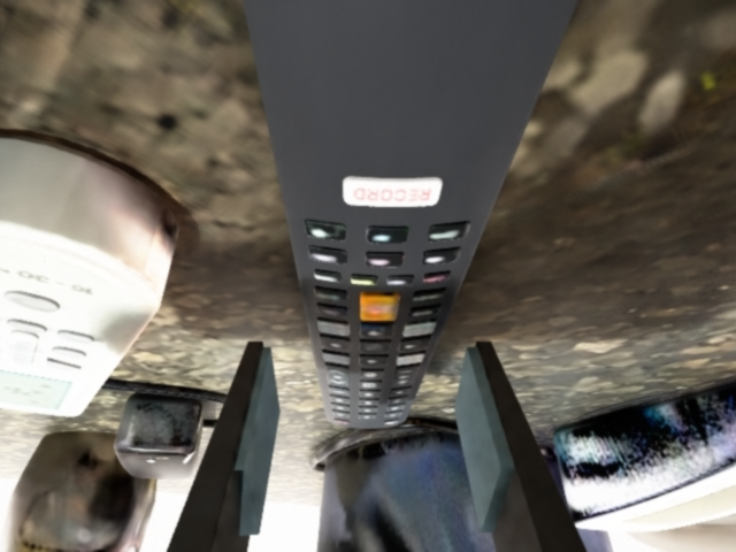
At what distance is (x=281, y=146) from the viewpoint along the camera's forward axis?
0.230 ft

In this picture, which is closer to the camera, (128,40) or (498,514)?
(128,40)

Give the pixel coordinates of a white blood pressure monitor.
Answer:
(713, 455)

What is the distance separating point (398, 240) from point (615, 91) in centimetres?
4.5

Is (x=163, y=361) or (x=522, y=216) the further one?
(x=163, y=361)

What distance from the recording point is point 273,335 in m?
0.162

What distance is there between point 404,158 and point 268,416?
86mm

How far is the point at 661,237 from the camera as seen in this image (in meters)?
0.115

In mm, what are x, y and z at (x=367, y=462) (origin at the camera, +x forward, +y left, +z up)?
(296, 1, -122)

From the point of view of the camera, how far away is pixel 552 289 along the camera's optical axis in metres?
0.136

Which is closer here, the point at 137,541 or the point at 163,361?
the point at 163,361

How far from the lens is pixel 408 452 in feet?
0.910

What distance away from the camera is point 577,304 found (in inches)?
5.68

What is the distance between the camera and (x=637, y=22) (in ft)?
0.227

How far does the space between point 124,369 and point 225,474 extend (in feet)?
0.392

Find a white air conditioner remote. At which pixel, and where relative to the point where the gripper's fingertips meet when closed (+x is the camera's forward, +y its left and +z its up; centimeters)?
(32, 214), offset (-6.2, 5.7, 4.2)

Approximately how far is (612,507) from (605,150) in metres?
0.213

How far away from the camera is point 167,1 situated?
65mm

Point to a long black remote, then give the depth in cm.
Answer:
(408, 144), 6.7 cm

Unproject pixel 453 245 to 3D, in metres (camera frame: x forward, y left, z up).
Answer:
(0.091, -0.017, 0.006)

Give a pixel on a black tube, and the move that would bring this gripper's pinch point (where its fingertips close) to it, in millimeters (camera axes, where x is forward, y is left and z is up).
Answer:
(329, 450), offset (164, 26, -85)
